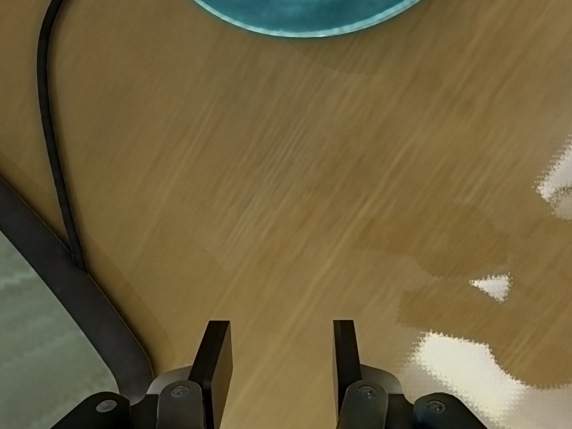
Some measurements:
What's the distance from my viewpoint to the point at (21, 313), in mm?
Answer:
305 mm
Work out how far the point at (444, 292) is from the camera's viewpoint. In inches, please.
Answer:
10.7 in
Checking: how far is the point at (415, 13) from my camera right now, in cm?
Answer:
25.7 cm
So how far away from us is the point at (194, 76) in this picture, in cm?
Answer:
30.7 cm
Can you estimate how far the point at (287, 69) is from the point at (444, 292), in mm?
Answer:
150 mm
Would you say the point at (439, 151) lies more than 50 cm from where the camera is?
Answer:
no
